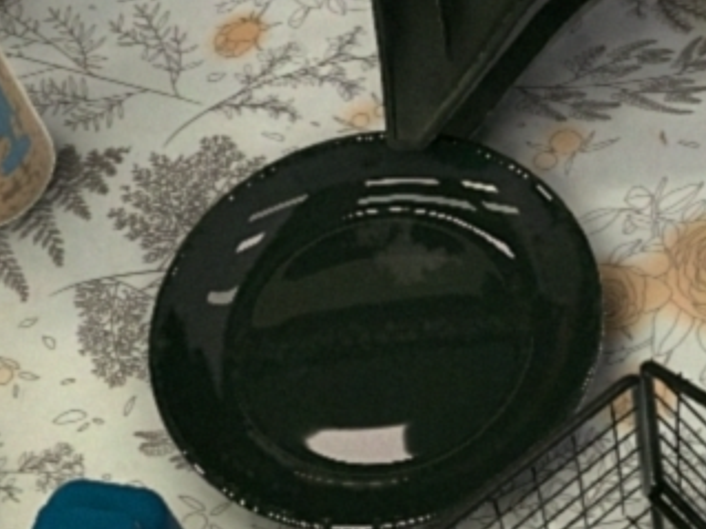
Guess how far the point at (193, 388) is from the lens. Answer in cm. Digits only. 57.3
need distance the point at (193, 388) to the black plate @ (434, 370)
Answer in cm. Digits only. 8.1
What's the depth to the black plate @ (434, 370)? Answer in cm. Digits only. 56.5
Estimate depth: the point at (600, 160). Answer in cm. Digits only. 60.5
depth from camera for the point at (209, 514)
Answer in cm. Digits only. 56.0
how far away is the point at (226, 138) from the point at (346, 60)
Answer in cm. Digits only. 5.5
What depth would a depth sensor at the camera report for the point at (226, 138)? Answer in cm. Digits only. 64.1
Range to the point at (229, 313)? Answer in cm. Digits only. 59.2
